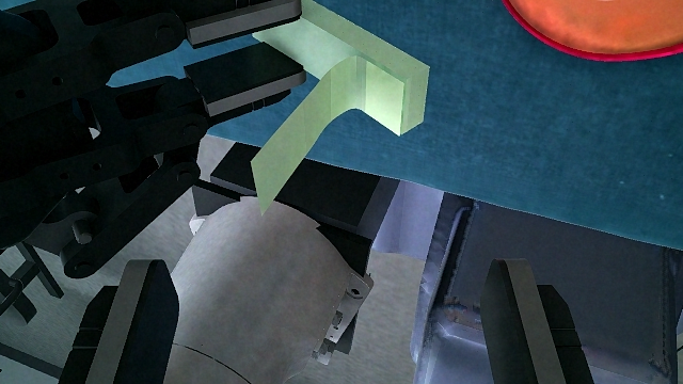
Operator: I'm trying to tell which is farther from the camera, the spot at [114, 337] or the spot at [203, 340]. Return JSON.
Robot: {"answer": "spot at [203, 340]"}
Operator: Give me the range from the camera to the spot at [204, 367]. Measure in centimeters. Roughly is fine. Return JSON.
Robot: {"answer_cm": 39}
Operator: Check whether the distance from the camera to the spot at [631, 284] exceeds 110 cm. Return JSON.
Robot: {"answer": false}
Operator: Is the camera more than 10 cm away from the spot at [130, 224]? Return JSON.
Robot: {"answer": true}
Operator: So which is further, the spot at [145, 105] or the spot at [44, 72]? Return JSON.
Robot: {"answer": "spot at [145, 105]"}
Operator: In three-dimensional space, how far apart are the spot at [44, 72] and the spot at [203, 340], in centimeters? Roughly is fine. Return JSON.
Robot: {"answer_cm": 30}
